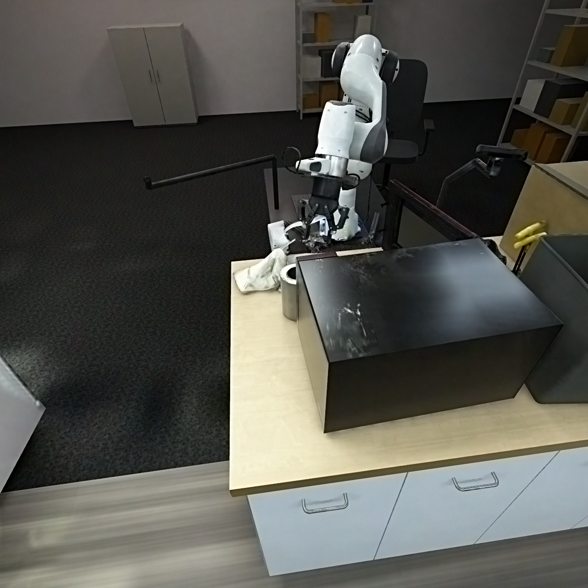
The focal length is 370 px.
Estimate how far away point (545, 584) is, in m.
1.33
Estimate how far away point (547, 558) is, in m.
1.39
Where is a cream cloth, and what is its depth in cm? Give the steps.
Location: (269, 272)
Endpoints: (238, 289), (289, 261)
Size in pixels = √((289 - 238)² + (289 - 261)²) = 58 px
True size ≈ 20.7 cm
Depth = focal length · true size / size in pixels = 370 · 20.7 / 58 = 132.1 cm
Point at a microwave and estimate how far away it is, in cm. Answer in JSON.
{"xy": [415, 357], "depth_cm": 70.5}
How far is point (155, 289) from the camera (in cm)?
262.2
